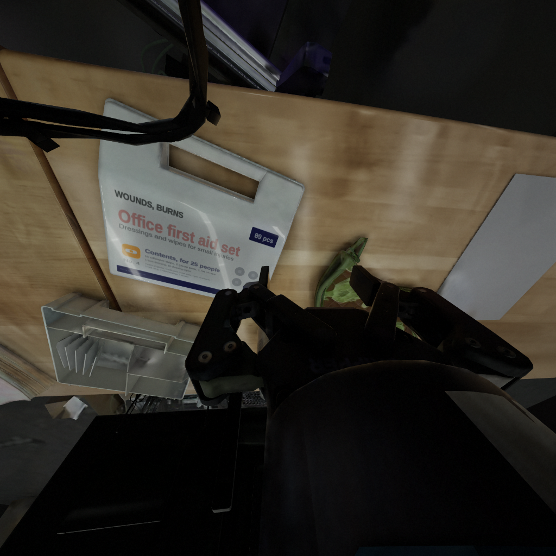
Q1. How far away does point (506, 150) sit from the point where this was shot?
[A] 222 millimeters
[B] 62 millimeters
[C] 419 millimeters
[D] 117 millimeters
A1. [A] 222 millimeters

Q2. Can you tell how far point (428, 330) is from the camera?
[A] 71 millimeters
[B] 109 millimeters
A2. [B] 109 millimeters

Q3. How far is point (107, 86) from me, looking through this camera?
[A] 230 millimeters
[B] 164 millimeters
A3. [B] 164 millimeters

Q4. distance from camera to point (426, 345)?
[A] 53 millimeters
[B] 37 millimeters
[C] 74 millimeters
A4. [C] 74 millimeters

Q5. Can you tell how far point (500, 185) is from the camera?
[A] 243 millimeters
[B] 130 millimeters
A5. [A] 243 millimeters

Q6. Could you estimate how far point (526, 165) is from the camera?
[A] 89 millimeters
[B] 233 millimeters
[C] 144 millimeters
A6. [B] 233 millimeters

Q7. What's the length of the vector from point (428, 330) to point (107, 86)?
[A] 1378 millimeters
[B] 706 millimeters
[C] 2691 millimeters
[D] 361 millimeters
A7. [D] 361 millimeters

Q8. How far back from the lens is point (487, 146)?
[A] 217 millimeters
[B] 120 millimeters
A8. [A] 217 millimeters

